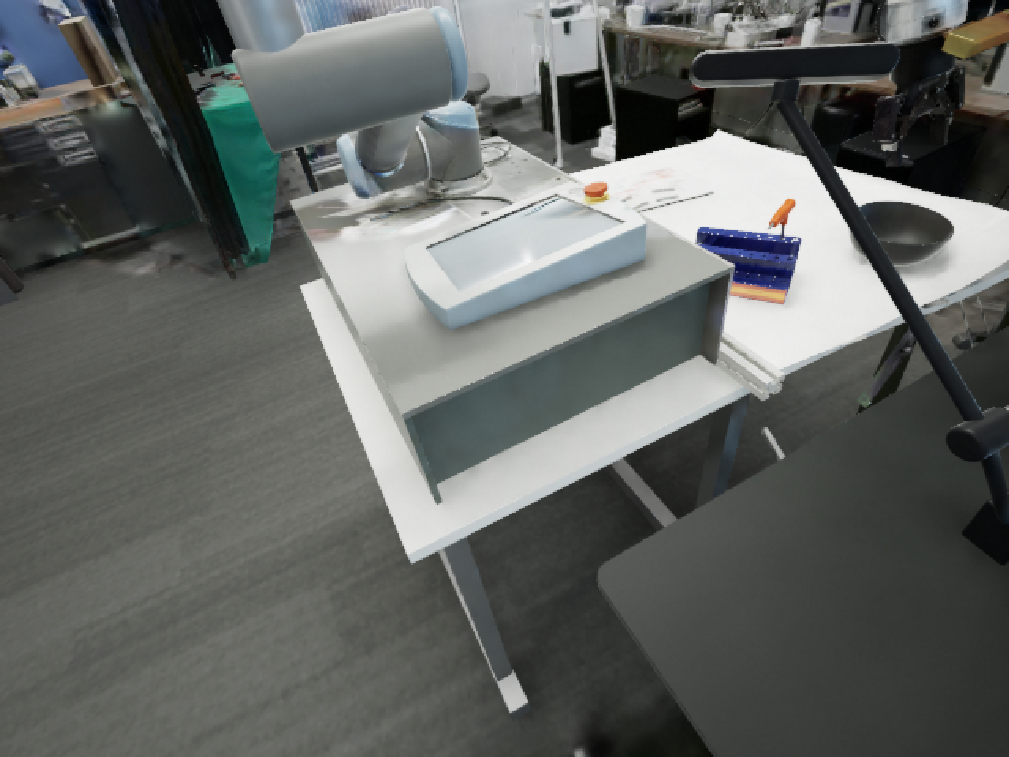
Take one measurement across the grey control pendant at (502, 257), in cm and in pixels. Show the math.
Real size: about 35.2 cm
Edge pixels: (414, 290), (633, 210)
Size in the image = sqrt((633 - 414)^2 + (290 - 210)^2) = 233 px
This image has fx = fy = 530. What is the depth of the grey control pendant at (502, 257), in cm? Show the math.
Depth = focal length * real size / size in the image = 530 * 35.2 / 233 = 80.1 cm
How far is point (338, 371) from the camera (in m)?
1.031
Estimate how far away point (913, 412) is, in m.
0.798
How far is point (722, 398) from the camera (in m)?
0.854
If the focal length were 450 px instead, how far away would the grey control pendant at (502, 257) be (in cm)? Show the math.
Depth = focal length * real size / size in the image = 450 * 35.2 / 233 = 68.0 cm
